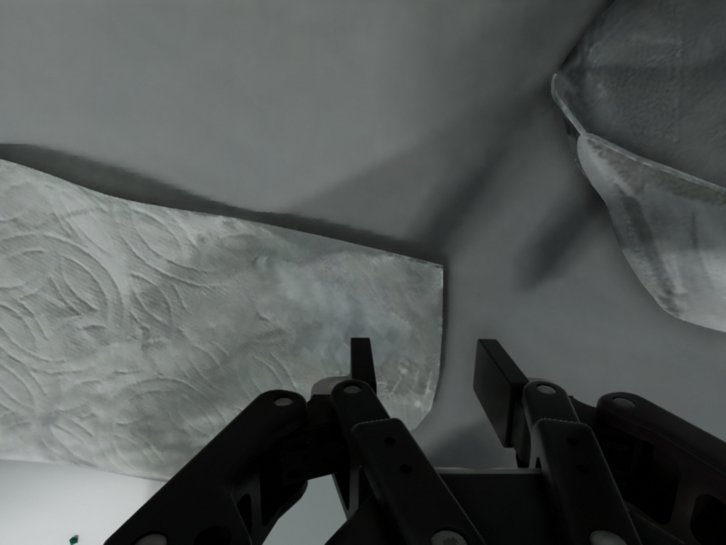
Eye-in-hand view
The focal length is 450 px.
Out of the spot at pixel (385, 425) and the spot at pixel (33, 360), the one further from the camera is the spot at pixel (33, 360).
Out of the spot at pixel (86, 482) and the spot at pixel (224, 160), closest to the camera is the spot at pixel (224, 160).
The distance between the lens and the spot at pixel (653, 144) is 15.5 cm.
